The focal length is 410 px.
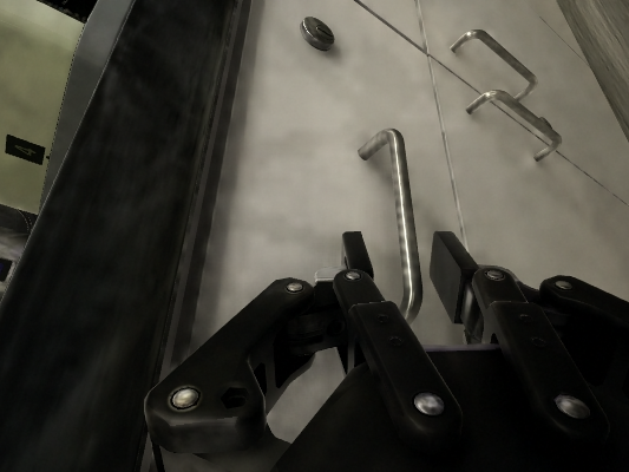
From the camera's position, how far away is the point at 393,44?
31.5 cm

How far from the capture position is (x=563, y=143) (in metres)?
0.474

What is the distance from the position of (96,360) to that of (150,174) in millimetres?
61

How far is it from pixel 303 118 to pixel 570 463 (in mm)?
180

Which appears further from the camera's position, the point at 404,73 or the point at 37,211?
the point at 37,211

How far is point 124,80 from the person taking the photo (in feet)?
0.480

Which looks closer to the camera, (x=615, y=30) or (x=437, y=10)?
(x=437, y=10)

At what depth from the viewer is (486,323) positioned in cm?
11.0

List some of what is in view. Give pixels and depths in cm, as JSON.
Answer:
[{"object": "cabinet door", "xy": [543, 10], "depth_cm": 79.0}]

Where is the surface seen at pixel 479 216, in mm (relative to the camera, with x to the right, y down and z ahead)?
(112, -13, 277)

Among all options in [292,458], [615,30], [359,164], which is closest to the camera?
[292,458]

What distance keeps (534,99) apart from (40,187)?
535mm

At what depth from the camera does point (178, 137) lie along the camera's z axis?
5.89 inches

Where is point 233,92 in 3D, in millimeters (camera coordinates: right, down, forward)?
(-38, -68, 193)

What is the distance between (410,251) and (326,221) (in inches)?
1.64

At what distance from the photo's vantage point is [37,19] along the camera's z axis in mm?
266

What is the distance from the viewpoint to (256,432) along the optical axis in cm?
8.0

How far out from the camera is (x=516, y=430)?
0.076 m
